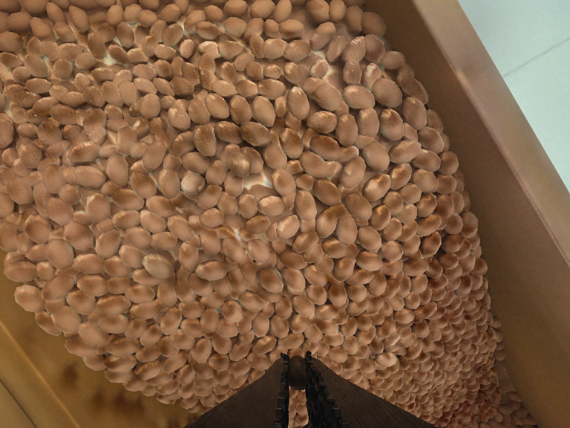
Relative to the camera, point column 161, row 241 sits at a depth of 6 inches.
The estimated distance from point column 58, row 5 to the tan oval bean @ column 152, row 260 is 6 inches.
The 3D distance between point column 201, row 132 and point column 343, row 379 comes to 5 inches.
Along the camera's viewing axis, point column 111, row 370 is 6 inches out.
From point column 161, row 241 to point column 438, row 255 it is 7 inches.
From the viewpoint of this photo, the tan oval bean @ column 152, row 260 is 6 inches away.
